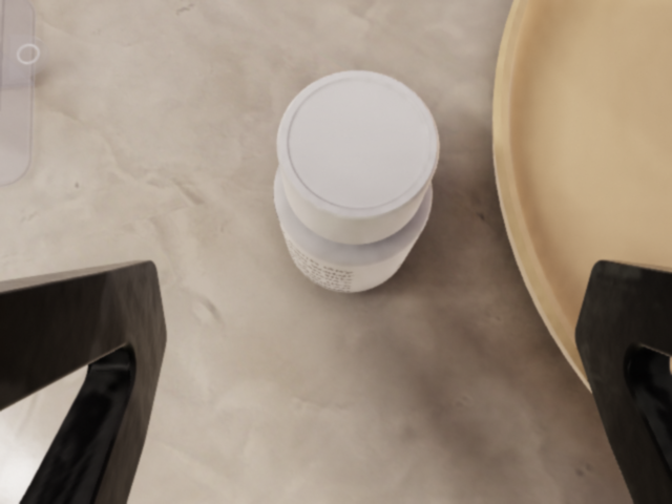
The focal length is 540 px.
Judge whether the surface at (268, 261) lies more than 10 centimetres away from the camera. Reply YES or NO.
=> YES
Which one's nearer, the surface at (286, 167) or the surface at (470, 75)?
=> The surface at (286, 167)
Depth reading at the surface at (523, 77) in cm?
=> 14.9 centimetres
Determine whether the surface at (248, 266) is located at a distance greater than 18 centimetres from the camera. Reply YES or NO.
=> NO
